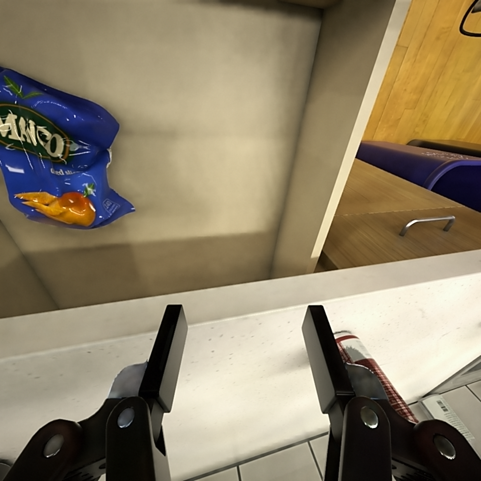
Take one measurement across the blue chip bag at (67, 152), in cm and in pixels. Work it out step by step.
Real span ≈ 11.0 cm
Edges: (67, 93), (67, 227)
Span in the image = 227 − 93 = 134 px
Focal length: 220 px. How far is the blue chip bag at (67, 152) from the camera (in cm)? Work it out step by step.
Distance from the camera = focal length × real span / span in the image = 220 × 11.0 / 134 = 18.1 cm
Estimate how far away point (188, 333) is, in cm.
18.3
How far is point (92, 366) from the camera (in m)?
0.177
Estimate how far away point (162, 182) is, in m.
0.267
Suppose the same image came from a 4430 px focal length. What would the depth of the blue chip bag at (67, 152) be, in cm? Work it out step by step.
Distance from the camera = focal length × real span / span in the image = 4430 × 11.0 / 134 = 363.7 cm
